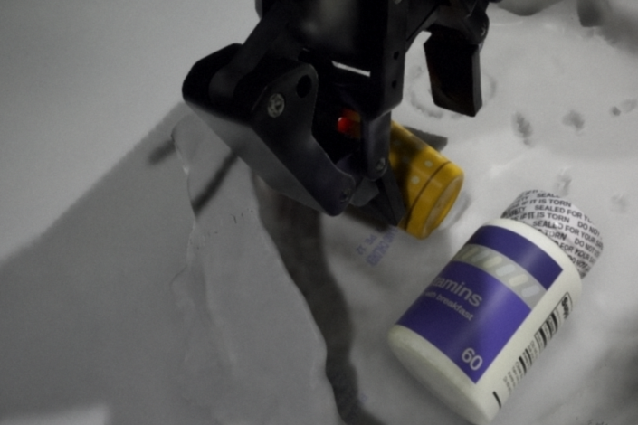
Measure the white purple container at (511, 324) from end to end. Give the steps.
Real span ≈ 7.4 cm
Edges: (428, 390), (550, 238)
Span in the image = sqrt((550 - 428)^2 + (390 - 238)^2) = 195 px
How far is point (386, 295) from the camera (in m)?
0.234
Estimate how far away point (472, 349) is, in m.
0.179
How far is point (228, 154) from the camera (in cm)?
19.7
